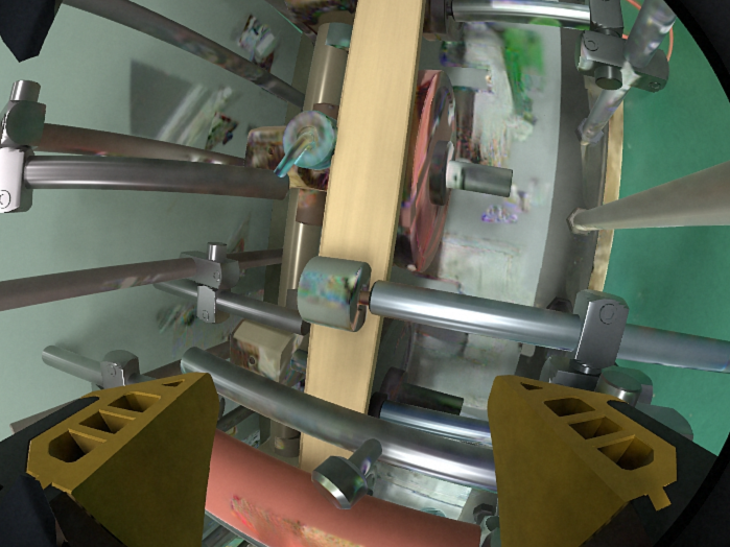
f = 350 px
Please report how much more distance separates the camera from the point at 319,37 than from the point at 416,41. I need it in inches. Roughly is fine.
8 in.
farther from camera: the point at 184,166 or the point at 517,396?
The point at 184,166.
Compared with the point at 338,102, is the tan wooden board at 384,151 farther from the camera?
No.
